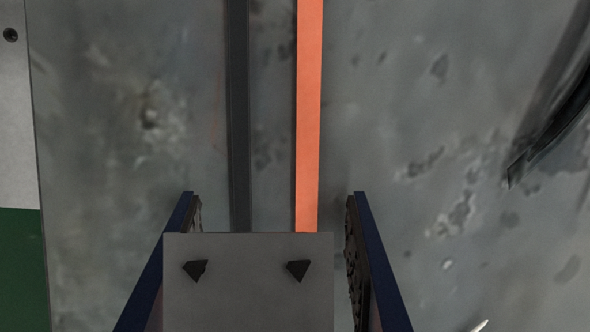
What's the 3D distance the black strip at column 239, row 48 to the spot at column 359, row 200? 0.06 m
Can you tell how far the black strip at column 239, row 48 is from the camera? 0.19 m
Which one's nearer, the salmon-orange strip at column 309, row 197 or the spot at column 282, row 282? the spot at column 282, row 282
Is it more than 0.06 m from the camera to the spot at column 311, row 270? yes
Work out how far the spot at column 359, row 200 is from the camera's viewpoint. 0.20 m
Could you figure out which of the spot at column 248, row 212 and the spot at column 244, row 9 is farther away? the spot at column 248, row 212
